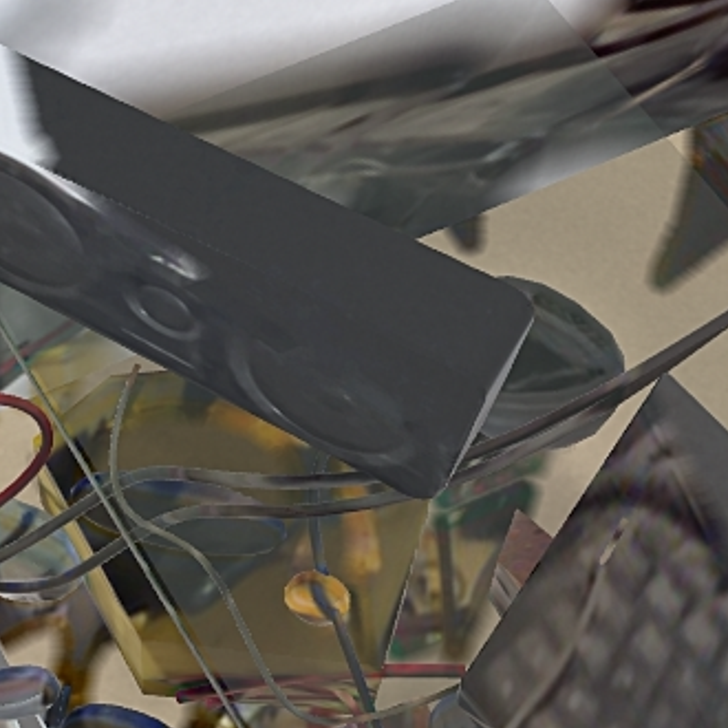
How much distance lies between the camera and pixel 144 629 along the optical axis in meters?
0.952

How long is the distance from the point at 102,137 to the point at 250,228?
75 millimetres

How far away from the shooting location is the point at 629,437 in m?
0.820

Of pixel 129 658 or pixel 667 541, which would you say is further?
pixel 129 658

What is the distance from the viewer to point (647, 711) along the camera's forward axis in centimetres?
75.6

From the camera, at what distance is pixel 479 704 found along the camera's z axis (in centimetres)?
75.2

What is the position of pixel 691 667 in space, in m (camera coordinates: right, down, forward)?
(0.132, 0.122, 0.767)

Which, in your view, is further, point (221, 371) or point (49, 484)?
point (49, 484)

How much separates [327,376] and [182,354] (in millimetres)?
81

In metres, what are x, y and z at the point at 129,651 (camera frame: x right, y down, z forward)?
(-0.123, 0.150, 0.997)

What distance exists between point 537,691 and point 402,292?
0.554ft

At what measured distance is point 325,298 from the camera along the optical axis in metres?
0.726

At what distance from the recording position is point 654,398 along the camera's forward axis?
2.728ft

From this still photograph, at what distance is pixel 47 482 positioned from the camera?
3.329ft

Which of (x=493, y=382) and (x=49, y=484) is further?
(x=49, y=484)

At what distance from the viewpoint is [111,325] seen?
0.828 m

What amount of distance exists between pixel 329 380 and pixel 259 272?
6.2cm

